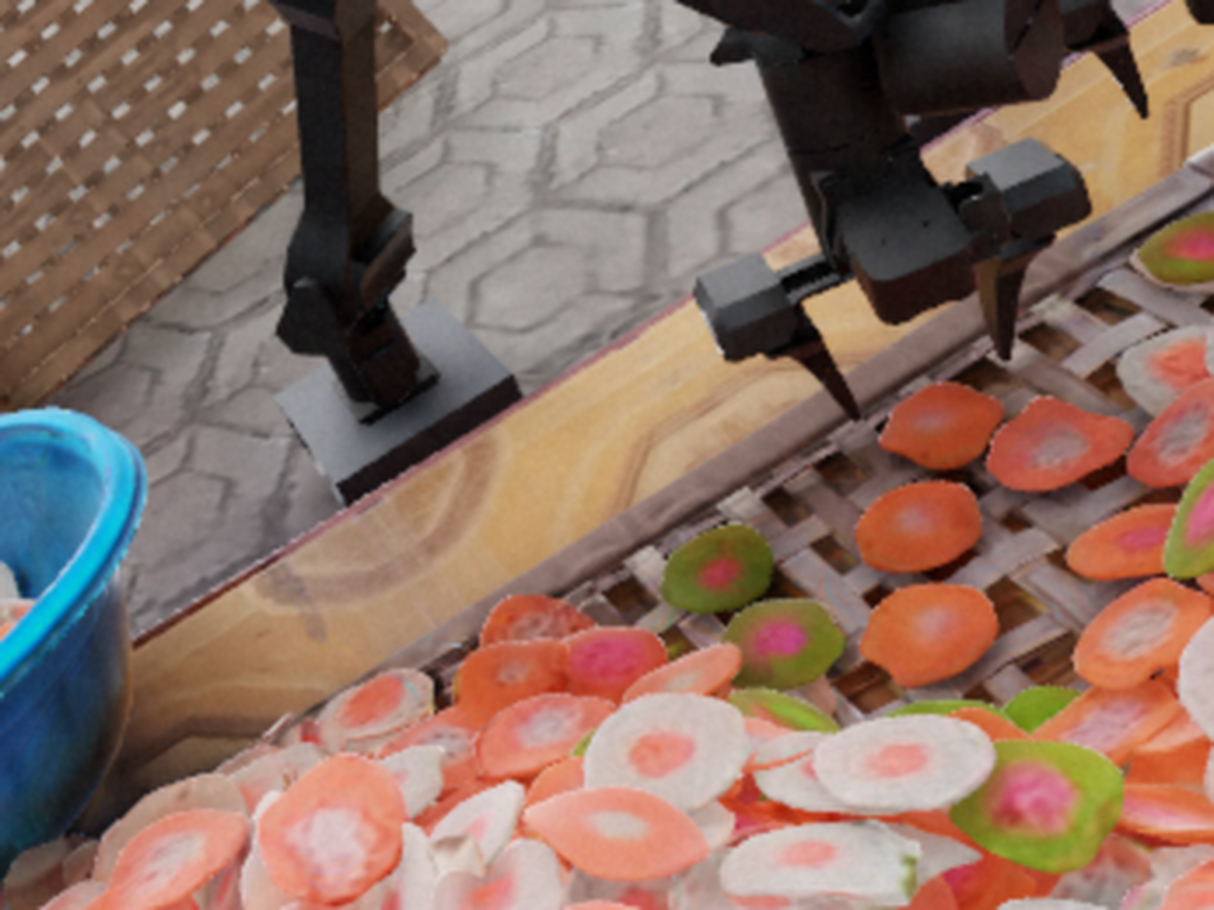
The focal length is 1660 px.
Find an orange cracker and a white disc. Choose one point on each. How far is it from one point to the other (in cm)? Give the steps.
Orange cracker: at (502, 677), depth ≈ 83.5 cm
White disc: at (865, 764), depth ≈ 64.3 cm
Difference in the image plane ≈ 12.6 cm
Depth difference = 83.5 - 64.3 = 19.2 cm
Total distance = sqrt(difference in the image plane^2 + depth difference^2) = sqrt(12.6^2 + 19.2^2) = 23.0 cm
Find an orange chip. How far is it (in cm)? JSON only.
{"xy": [935, 421], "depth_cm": 87.9}
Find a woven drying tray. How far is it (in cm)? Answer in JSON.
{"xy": [222, 222], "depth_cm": 146.5}
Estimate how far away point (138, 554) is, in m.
1.264
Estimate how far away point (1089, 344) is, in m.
0.882
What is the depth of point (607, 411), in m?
1.035
